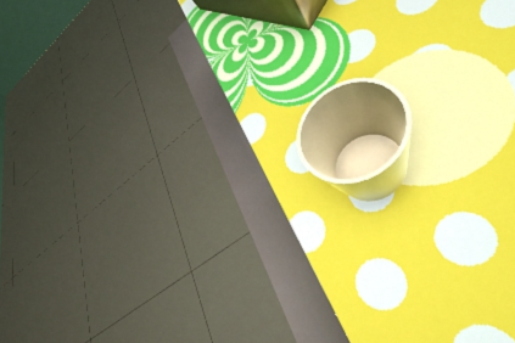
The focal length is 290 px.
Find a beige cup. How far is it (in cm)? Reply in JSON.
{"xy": [332, 147], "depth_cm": 16.5}
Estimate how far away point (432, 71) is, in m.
0.167
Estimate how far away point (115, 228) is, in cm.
132.9
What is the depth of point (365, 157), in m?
0.165
